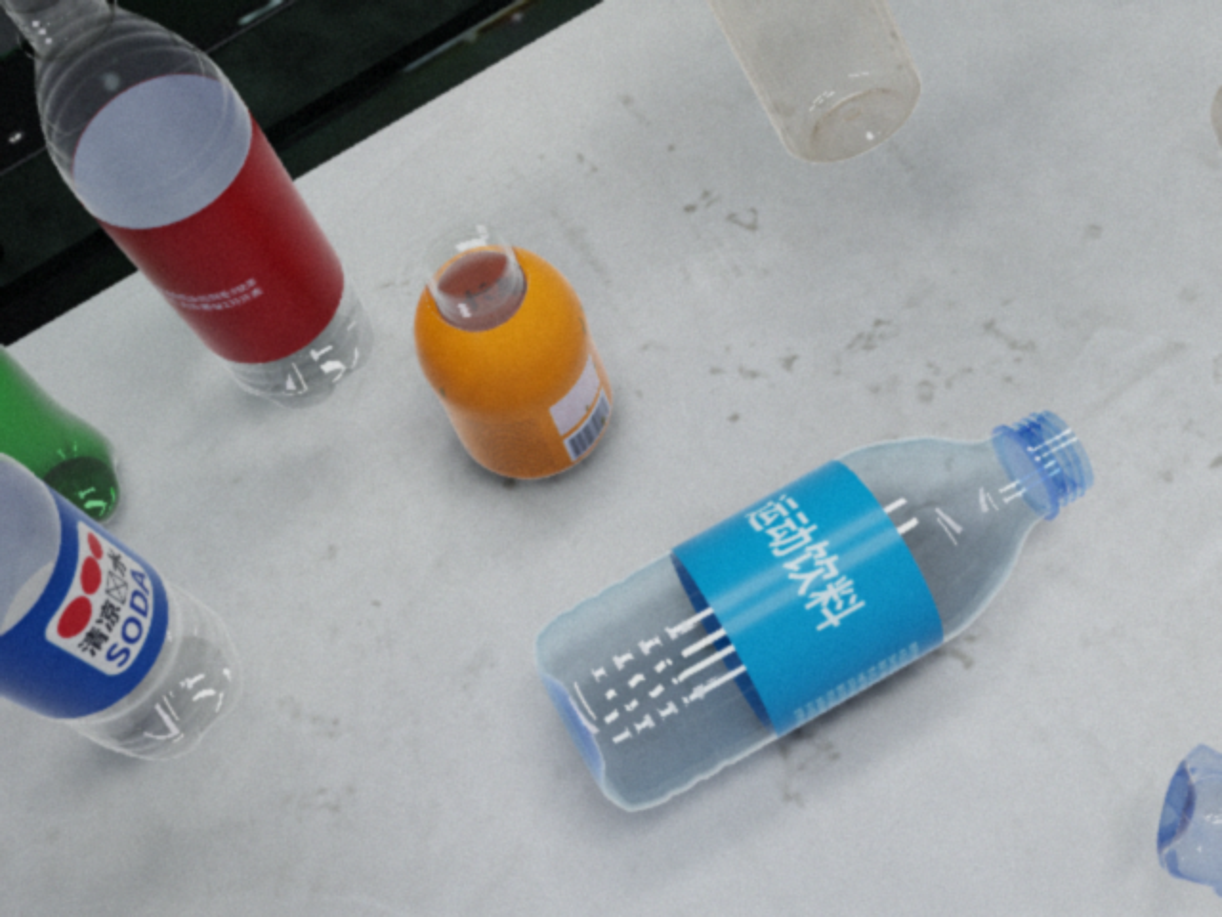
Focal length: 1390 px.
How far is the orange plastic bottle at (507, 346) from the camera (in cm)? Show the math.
True size ≈ 6.2 cm
Edges: (429, 386), (583, 309)
Apparent size = sqrt((583 - 429)^2 + (386 - 309)^2) = 172 px
Distance = focal length * true size / apparent size = 1390 * 6.2 / 172 = 50.1 cm
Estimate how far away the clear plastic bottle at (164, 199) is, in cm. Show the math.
True size ≈ 6.3 cm
Edges: (110, 238), (262, 132)
Apparent size = sqrt((262 - 110)^2 + (238 - 132)^2) = 185 px
Distance = focal length * true size / apparent size = 1390 * 6.3 / 185 = 47.3 cm
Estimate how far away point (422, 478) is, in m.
0.572
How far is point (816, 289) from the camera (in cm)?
58.0
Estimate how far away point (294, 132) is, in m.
0.673
